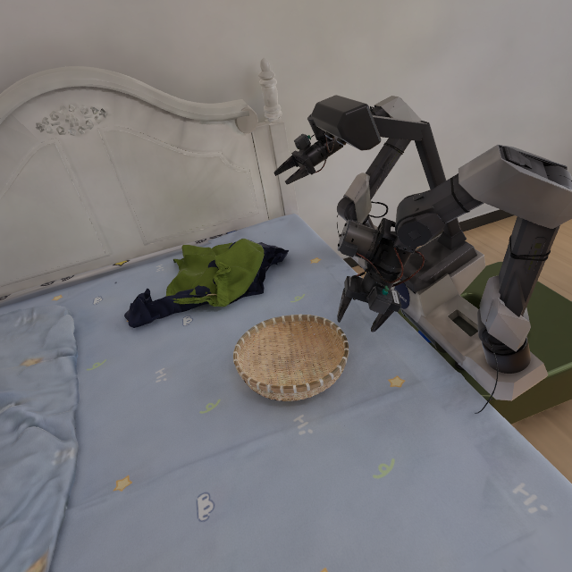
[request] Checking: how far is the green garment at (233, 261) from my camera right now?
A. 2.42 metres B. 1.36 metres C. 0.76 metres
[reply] B
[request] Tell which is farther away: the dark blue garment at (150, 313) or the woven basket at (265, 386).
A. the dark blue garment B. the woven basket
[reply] A
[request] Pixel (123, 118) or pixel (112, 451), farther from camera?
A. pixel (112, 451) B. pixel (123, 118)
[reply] B
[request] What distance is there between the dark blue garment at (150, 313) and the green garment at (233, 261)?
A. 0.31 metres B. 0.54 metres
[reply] A
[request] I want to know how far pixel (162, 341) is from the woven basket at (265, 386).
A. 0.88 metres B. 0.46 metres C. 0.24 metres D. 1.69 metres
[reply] B
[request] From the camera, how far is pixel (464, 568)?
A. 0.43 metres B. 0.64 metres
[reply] B
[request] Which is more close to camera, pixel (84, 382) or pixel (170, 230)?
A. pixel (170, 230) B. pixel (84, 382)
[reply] B
